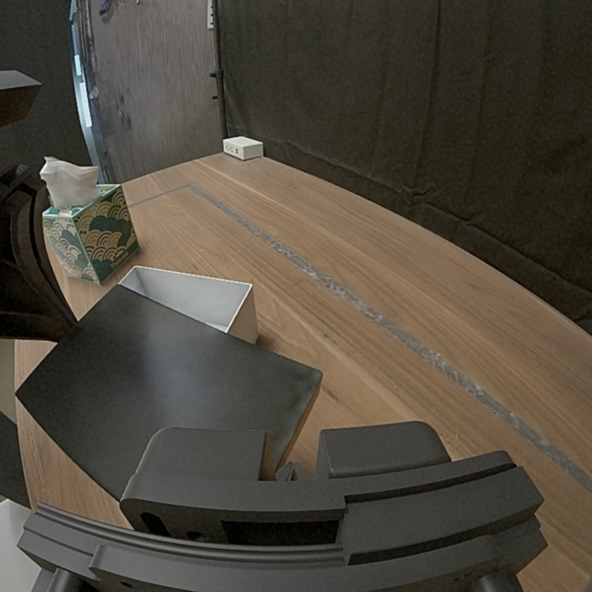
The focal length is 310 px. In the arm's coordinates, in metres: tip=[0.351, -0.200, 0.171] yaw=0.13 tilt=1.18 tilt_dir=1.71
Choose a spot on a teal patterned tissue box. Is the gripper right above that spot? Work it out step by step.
Teal patterned tissue box: pixel (86, 256)
Spot straight below the gripper: (295, 506)
Error right in the picture ≈ -0.315 m
Error up in the picture ≈ 0.307 m
Picture right, in the arm's axes = (cos(yaw), sin(yaw)) = (cos(0.13), sin(0.13)) = (0.992, 0.130)
Picture up, in the arm's axes = (-sin(yaw), cos(yaw)) = (-0.130, 0.992)
Move = error right × picture right + error up × picture up = -0.315 × (0.992, 0.130) + 0.307 × (-0.130, 0.992) = (-0.352, 0.264) m
Target = tip + move = (0.351, -0.200) + (-0.352, 0.264) = (-0.001, 0.064) m
Length of the move = √((-0.352)² + 0.264²) = 0.440 m
Lined up (within 0.02 m)? 0.440 ≥ 0.02, so no
